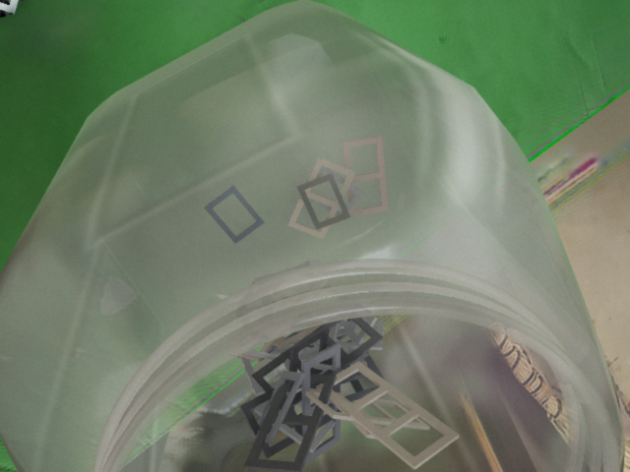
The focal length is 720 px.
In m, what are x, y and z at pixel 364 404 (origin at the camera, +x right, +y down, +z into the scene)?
(0.013, 0.043, 0.182)

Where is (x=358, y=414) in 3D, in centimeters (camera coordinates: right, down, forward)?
(1.1, 4.5, 17.9)

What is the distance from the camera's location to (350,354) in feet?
0.66

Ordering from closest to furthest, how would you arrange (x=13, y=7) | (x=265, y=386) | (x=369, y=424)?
1. (x=369, y=424)
2. (x=265, y=386)
3. (x=13, y=7)

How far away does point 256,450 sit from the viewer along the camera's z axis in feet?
0.57

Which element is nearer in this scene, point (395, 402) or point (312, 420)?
point (312, 420)

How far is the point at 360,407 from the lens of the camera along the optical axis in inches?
7.13

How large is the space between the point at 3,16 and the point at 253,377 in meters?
0.15

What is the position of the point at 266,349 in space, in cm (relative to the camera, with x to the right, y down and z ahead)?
(-1.4, 3.4, 21.2)

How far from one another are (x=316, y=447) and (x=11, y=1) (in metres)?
0.17

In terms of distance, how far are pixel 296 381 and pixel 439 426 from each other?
0.121 ft

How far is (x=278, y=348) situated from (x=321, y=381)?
3.2 centimetres

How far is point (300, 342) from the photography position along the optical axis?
0.20 m

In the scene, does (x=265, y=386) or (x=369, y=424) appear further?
(x=265, y=386)

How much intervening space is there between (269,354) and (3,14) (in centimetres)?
14.5

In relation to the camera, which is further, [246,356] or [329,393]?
[246,356]

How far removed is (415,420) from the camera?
19.9 cm

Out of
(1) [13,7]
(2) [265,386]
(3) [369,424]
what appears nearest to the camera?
(3) [369,424]

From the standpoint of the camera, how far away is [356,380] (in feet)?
0.67

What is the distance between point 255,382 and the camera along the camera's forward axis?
0.21m

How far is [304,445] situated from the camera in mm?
172

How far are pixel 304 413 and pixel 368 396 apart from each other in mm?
17

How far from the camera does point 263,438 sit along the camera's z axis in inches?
7.00
